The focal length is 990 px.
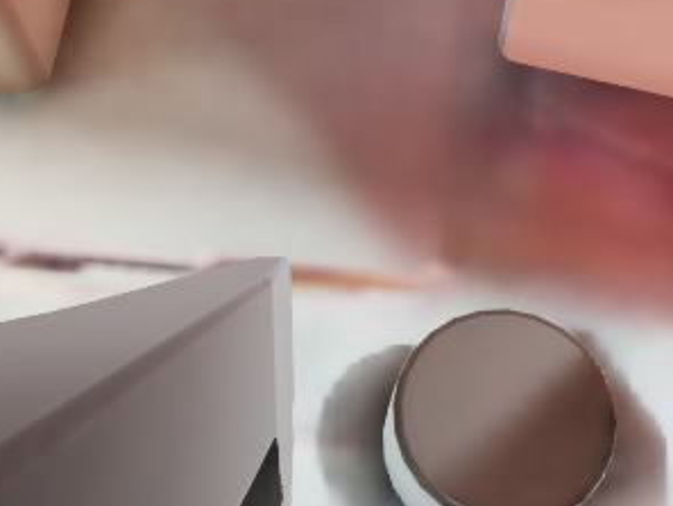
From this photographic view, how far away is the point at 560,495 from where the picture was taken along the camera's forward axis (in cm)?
7.1

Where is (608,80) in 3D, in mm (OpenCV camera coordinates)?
(26, -17, 96)

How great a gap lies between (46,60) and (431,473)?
0.05 meters

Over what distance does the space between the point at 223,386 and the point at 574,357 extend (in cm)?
4.2

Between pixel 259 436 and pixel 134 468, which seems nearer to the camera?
pixel 134 468

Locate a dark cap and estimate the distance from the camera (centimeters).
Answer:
[508,395], 7.4 centimeters

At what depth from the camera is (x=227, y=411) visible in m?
0.04

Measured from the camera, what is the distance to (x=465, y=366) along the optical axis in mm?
74

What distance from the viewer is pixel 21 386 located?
0.078ft

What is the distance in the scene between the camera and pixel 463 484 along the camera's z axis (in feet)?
0.23

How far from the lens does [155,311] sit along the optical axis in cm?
3.8

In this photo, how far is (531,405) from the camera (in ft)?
0.24

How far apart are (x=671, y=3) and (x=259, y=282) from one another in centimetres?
5.1

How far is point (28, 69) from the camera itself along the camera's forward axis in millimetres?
93

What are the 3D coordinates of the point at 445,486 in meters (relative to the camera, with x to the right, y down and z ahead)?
(0.008, 0.017, 0.071)
